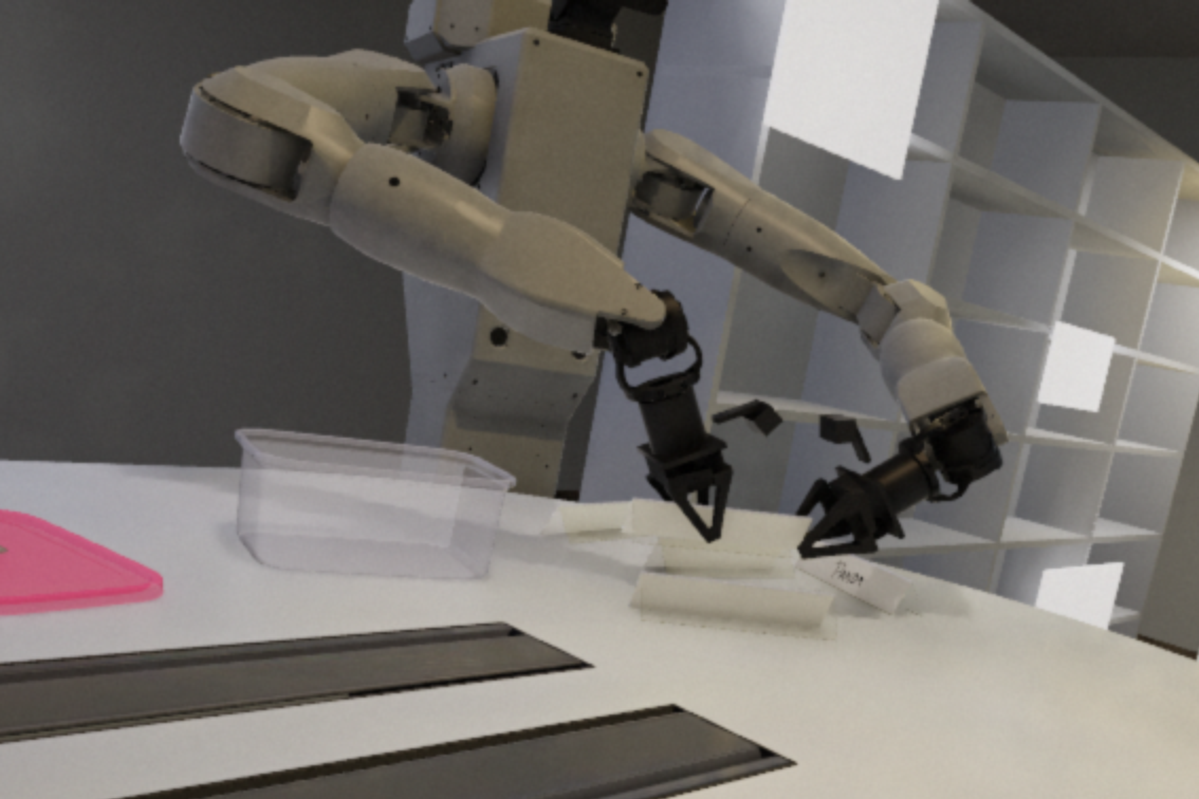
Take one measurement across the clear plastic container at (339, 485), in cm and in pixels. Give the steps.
Actual size ≈ 23.2 cm
Edge pixels: (239, 496), (498, 523)
Size in the image = √((498 − 239)² + (523 − 496)²) = 260 px
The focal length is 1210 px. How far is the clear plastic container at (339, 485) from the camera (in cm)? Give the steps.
Depth = focal length × actual size / size in the image = 1210 × 23.2 / 260 = 108.0 cm
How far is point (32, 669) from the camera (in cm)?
72.2
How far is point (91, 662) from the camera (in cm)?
75.0
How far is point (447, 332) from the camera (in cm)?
165.0
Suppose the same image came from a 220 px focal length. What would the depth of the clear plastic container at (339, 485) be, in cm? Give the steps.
Depth = focal length × actual size / size in the image = 220 × 23.2 / 260 = 19.6 cm
